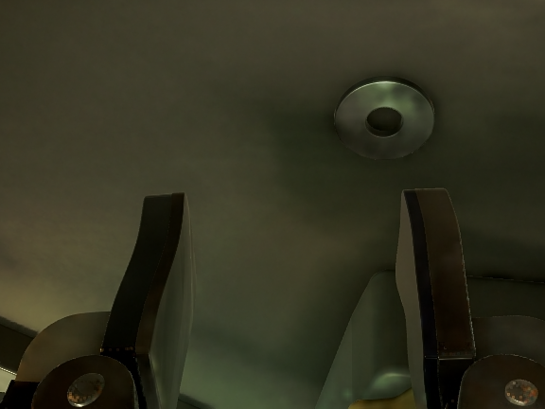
The camera's distance to the washer at (x=403, y=142) comes out to 16.1 cm.
From the viewpoint of this photo, the point at (x=149, y=51) is 15.4 cm away.
The range offset of the point at (x=246, y=14) beyond the point at (x=44, y=408) is 4.9 cm.
In this photo, of the point at (x=348, y=22) and the point at (x=321, y=168), the one closer to the camera is the point at (x=348, y=22).
The point at (x=366, y=277) lies at roughly 19.2 cm from the camera.
The depth of the point at (x=71, y=331) is 11.4 cm.
